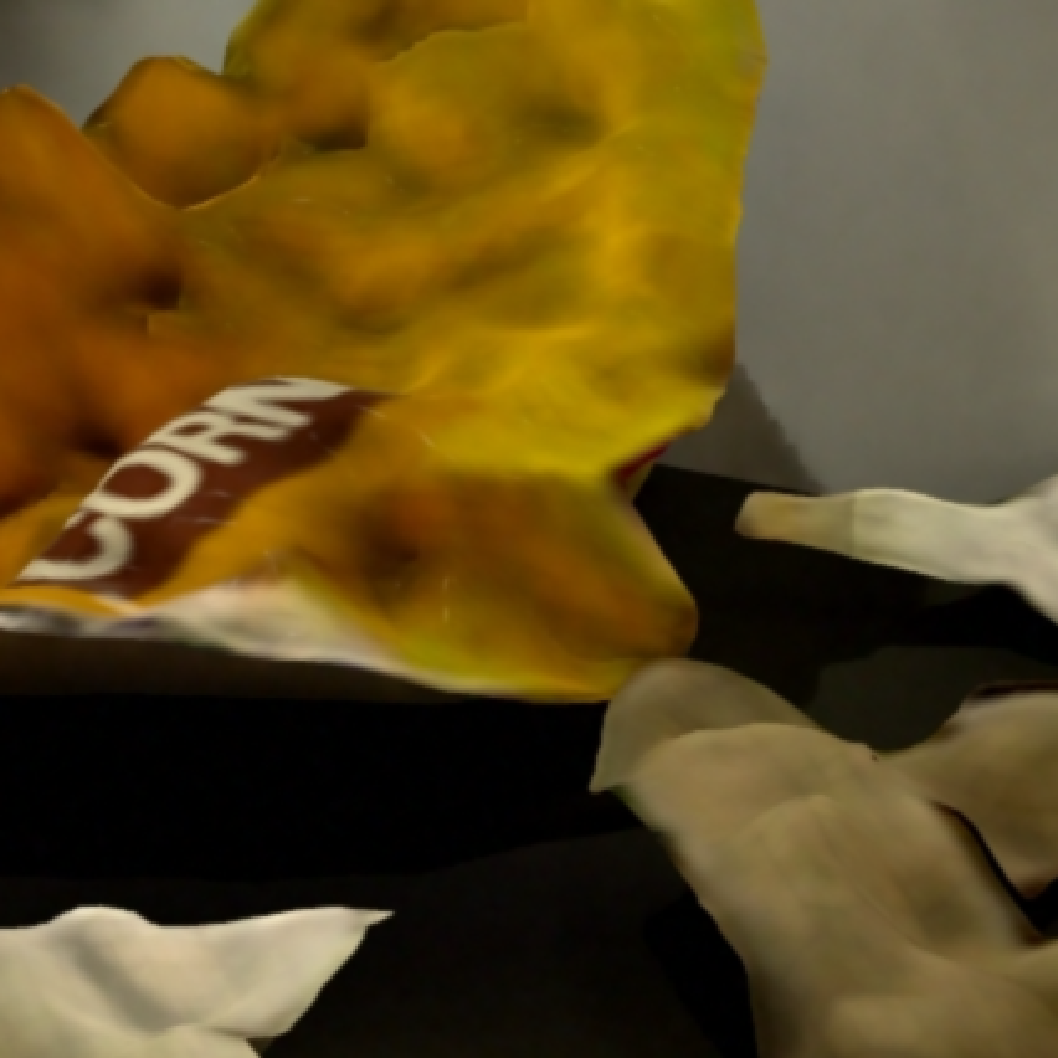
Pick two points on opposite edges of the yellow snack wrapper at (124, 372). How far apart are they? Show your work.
Physical size ≈ 6.0 cm
Edge pixels: (124, 74), (124, 692)
Size in the image = 692 - 74 = 618 px
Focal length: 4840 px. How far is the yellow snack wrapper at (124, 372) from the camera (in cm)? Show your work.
Distance = focal length × physical size / size in the image = 4840 × 6.0 / 618 = 47.0 cm
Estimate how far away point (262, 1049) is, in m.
0.394
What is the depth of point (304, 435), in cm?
43.4
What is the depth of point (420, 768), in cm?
46.3
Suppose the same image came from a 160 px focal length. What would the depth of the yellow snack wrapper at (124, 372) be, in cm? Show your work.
Distance = focal length × physical size / size in the image = 160 × 6.0 / 618 = 1.6 cm
